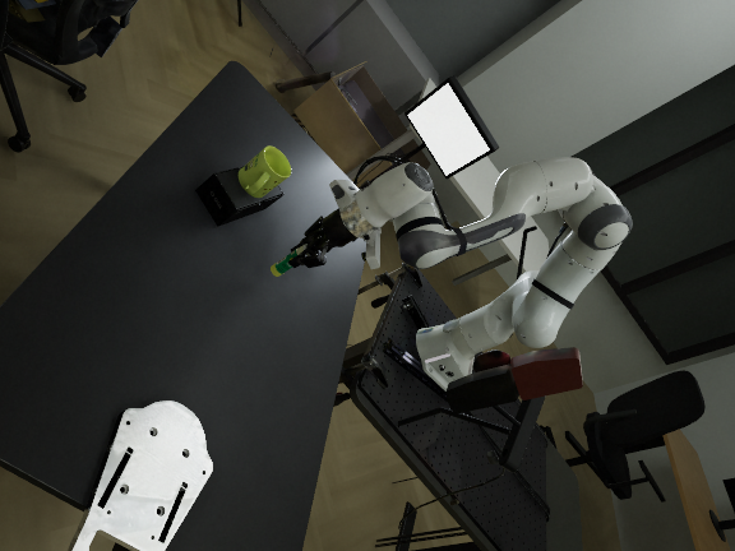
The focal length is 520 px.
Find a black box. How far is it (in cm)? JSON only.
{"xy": [227, 183], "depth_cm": 119.6}
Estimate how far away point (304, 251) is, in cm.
114.4
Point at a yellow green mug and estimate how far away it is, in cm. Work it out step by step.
Pixel: (254, 180)
Edges: (243, 188), (285, 155)
Span in the image = √((285 - 243)² + (188 - 155)²) = 53 px
Actual span ≈ 12.7 cm
Depth = focal length · actual span / span in the image = 520 · 12.7 / 53 = 124.6 cm
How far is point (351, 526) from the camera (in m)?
2.133
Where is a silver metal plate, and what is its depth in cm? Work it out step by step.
Pixel: (144, 475)
Edges: (99, 467), (193, 503)
Span in the image = √((193 - 99)² + (503 - 467)²) = 101 px
Actual span ≈ 16.7 cm
Depth = focal length · actual span / span in the image = 520 · 16.7 / 101 = 86.0 cm
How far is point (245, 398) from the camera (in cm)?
106.0
